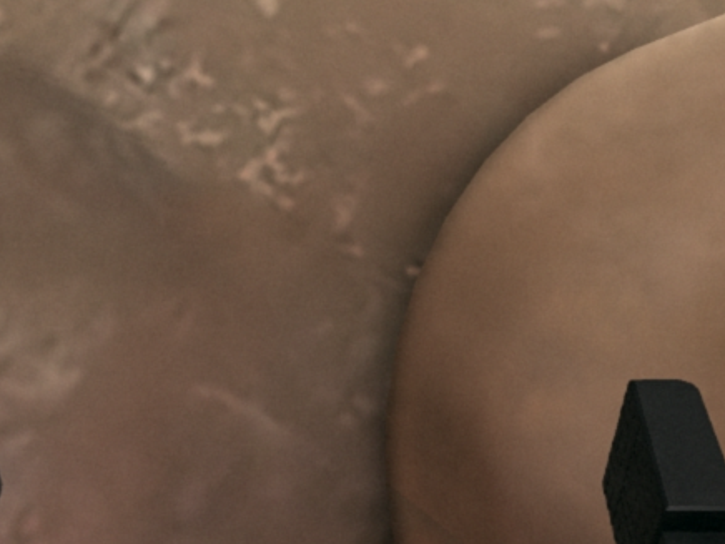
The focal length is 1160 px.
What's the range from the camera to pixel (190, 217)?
The distance between the lens and pixel (190, 217) is 29.4cm.
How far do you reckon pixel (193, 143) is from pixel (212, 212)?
As the crow flies, pixel (193, 143) to pixel (212, 212) is 1.8cm.
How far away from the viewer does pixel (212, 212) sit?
By my estimate, pixel (212, 212) is 29.6cm from the camera.
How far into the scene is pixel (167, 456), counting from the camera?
The image puts pixel (167, 456) at a depth of 29.4cm.
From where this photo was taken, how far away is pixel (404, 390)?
Seen from the camera, pixel (404, 390) lies at a depth of 29.9cm.
